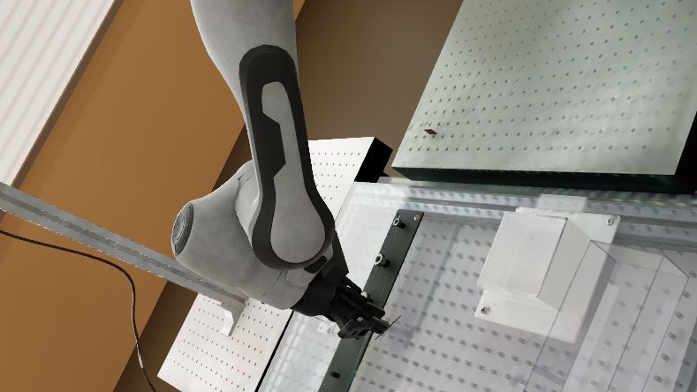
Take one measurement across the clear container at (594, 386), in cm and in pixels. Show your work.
Actual size ≈ 11.9 cm
Edge pixels: (555, 316), (657, 357)
Size in pixels = √((657 − 555)² + (357 − 316)²) = 110 px
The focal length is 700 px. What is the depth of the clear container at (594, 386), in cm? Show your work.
Depth = focal length × actual size / size in pixels = 700 × 11.9 / 110 = 75.7 cm
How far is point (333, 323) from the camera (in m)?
1.184
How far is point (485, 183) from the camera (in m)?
1.125
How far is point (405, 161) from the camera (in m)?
1.223
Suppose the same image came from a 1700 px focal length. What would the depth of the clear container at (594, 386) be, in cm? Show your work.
Depth = focal length × actual size / size in pixels = 1700 × 11.9 / 110 = 183.9 cm
